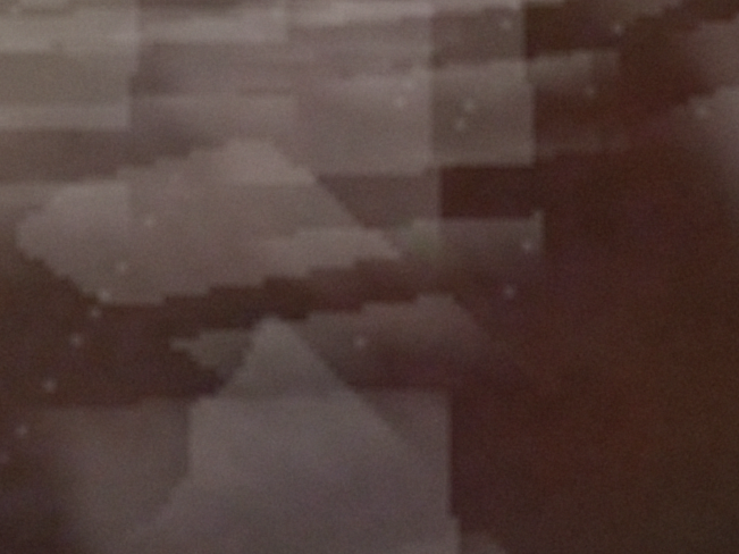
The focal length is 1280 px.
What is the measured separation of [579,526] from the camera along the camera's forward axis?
0.164 m

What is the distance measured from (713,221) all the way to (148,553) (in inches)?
3.33

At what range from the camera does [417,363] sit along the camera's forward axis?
6.47 inches

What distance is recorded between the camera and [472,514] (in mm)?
165

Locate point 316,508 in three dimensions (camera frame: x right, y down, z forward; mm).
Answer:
(-7, 30, 167)

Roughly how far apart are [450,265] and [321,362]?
0.021m

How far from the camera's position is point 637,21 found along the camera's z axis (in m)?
0.158

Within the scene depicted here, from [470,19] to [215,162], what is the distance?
3.7 cm

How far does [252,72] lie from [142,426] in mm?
48

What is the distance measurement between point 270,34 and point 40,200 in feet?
0.120

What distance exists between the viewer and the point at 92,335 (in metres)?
0.167

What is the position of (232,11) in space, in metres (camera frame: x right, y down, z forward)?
(-0.017, -0.034, 0.162)

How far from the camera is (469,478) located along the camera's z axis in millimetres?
165

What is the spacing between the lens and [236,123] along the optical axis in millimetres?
163

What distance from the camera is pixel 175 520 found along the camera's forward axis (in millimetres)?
169

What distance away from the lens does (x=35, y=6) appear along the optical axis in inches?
6.46

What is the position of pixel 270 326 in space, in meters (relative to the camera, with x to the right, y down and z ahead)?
(-0.013, 0.006, 0.165)
